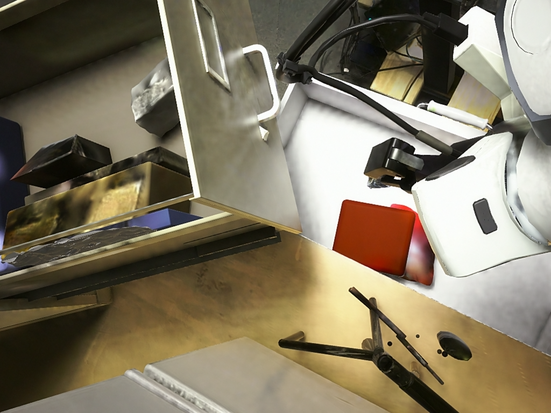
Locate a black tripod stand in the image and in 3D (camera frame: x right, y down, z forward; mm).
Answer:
(377, 354), at (104, 150, 521)

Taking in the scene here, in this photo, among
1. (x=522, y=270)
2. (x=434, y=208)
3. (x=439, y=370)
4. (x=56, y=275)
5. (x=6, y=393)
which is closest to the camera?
(x=434, y=208)

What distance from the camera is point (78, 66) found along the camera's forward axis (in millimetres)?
785

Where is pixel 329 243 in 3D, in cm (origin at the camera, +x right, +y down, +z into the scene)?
(9.6, 6.6, 91.9)

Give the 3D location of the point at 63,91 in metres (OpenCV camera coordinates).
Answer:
(-0.328, -0.179, 0.792)

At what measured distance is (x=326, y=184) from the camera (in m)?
0.935

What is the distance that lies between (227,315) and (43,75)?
46.8 centimetres

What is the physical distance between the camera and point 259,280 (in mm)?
801

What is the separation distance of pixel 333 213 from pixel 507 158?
618 mm

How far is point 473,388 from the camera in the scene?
689 millimetres

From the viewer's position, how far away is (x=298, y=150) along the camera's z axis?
3.149 feet

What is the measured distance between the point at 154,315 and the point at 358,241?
14.21 inches

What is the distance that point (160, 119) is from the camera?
68.5 cm

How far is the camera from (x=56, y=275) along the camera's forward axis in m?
0.628

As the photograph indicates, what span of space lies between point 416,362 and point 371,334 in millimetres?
72

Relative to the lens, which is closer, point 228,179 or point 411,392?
point 228,179

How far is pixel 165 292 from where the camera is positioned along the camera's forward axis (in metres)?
0.847

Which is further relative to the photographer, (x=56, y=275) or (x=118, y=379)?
(x=56, y=275)
